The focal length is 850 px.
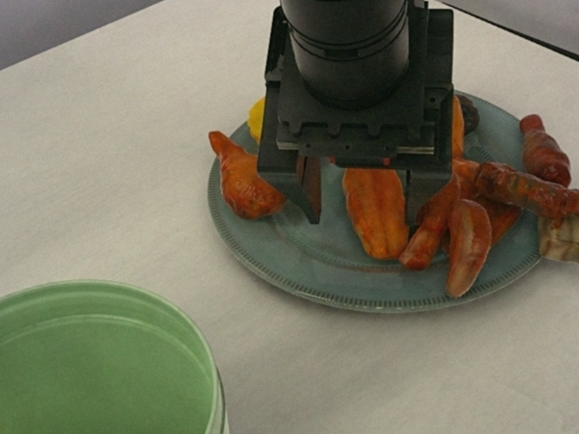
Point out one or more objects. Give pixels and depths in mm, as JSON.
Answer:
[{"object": "reddish-brown curved food", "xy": [472, 227], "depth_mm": 456}]

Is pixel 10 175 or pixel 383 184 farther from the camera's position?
pixel 10 175

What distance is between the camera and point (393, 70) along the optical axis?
0.41m

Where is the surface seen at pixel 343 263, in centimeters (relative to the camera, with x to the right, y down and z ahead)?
(3.1, 2.7, 49.6)

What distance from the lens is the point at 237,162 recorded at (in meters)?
0.53

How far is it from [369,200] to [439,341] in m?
0.10

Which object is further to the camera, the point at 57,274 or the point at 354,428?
the point at 57,274

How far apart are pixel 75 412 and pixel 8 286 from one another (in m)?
0.20

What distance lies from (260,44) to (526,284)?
32.9 cm

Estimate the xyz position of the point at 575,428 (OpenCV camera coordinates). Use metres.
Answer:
(0.143, 0.105, 0.425)

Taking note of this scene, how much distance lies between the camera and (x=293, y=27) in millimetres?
379

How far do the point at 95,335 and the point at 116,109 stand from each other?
14.44 inches

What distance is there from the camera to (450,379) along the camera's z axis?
0.45 metres

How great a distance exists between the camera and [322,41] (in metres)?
0.37

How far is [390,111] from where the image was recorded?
1.393ft

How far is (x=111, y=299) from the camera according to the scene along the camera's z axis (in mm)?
301

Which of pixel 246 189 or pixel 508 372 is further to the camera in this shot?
pixel 246 189

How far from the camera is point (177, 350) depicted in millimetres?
301
